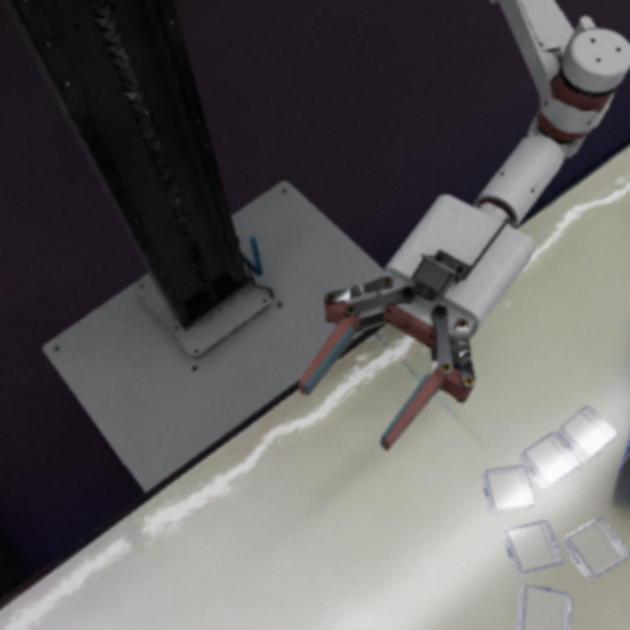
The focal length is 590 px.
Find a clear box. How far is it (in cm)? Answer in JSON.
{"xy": [584, 441], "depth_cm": 51.9}
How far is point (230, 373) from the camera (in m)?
0.99
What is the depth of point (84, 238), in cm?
163.2
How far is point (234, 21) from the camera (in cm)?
194.2
